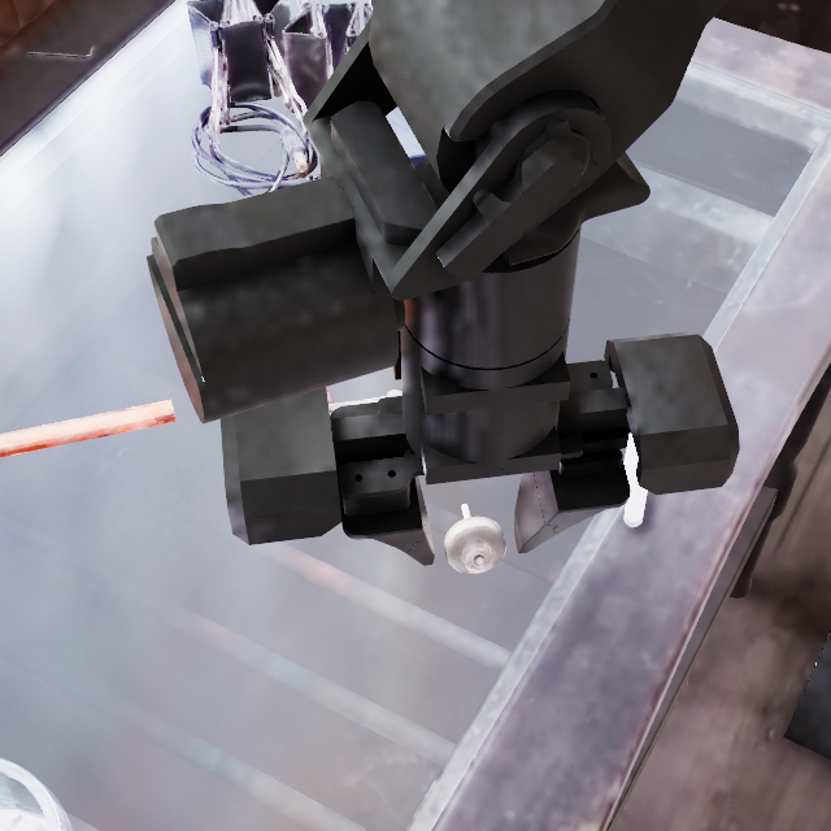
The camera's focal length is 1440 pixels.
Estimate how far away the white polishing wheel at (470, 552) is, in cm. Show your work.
Physical span ≈ 2.6 cm
Edges: (460, 572), (489, 519)
Span in the image = √((489 − 460)² + (572 − 519)²) = 60 px
Depth = focal length × physical span ÷ span in the image = 1440 × 2.6 ÷ 60 = 62.4 cm
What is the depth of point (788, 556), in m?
1.11
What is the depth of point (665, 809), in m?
0.98
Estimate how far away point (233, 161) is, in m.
0.73
